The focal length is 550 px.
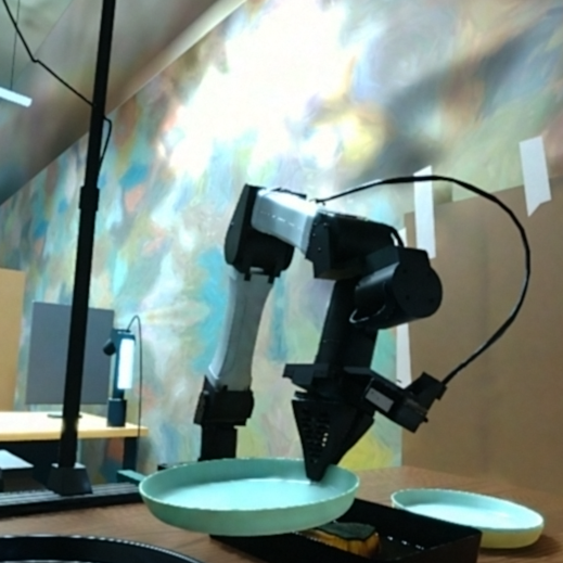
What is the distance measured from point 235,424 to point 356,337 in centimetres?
42.5

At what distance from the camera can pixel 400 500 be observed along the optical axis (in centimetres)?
79.4

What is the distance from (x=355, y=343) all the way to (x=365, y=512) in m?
0.269

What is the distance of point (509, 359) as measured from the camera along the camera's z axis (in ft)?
3.775

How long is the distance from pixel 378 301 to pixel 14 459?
1167 mm

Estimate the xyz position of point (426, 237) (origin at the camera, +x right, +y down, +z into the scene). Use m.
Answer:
(0.337, -0.101, 1.335)

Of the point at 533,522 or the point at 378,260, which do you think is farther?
the point at 533,522

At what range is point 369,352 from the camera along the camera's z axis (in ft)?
1.811

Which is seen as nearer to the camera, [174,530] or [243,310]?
[174,530]

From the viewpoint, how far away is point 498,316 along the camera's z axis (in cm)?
118.1

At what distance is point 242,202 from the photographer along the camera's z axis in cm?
79.1

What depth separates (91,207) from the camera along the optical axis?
79.8cm

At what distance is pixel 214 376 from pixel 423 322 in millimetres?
628

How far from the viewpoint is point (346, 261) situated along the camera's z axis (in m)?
0.567

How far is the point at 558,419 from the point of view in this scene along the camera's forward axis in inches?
41.92

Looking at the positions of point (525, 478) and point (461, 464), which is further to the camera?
point (461, 464)

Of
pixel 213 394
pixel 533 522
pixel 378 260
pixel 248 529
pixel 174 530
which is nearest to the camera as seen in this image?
pixel 248 529

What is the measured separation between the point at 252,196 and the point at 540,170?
0.679 metres

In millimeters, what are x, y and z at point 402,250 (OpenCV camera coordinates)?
(108, -27, 511)

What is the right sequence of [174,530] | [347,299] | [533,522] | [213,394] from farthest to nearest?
[213,394]
[533,522]
[174,530]
[347,299]

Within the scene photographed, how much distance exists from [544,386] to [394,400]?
0.751 meters

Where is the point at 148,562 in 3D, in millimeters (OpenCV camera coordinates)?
(-127, 268, 500)

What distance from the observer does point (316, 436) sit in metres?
0.524
